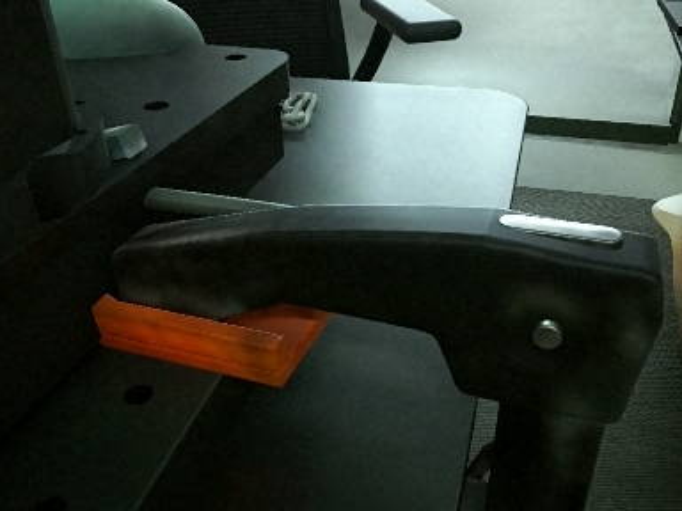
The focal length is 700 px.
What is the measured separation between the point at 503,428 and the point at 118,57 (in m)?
0.15

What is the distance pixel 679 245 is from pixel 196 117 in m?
1.39

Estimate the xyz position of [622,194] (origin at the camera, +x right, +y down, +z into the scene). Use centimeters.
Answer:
(81.2, -17.7, 199.3)

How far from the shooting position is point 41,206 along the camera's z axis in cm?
11.7

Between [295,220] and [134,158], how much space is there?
0.04 meters

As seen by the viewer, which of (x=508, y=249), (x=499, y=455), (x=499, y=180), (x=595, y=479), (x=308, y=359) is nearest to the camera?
(x=508, y=249)

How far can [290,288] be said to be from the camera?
0.12 m

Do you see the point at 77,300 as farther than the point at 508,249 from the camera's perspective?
Yes

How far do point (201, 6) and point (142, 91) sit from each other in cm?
106.1

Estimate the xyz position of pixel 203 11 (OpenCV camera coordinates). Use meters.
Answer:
(-0.226, -0.402, 1.152)

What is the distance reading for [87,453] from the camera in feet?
0.37

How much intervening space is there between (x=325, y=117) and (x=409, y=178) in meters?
0.06

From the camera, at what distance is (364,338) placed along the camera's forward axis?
0.15m

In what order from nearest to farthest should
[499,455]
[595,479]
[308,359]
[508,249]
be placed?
[508,249] → [499,455] → [308,359] → [595,479]

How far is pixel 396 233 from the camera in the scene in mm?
108

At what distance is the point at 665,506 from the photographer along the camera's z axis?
109.7cm

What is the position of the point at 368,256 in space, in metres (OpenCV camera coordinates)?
(0.004, 0.000, 0.111)

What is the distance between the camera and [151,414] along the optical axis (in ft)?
0.40

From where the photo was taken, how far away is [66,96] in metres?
0.12

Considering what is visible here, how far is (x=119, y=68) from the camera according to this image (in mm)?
187

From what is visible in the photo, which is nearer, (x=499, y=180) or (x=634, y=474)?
(x=499, y=180)

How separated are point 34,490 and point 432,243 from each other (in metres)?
0.07

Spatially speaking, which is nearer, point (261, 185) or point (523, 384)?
point (523, 384)
